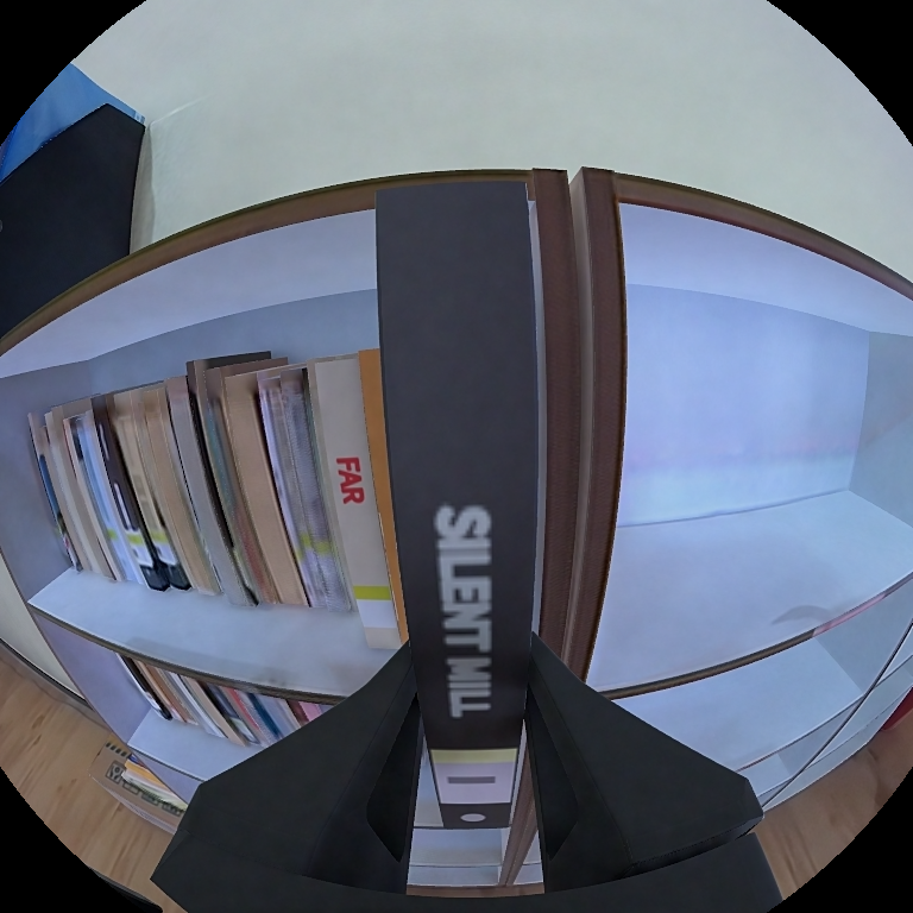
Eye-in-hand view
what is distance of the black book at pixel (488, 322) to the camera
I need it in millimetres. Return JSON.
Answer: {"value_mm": 60}
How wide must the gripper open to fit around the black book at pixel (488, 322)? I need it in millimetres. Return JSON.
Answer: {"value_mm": 27}
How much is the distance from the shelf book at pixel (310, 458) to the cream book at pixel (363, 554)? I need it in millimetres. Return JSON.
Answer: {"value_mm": 80}
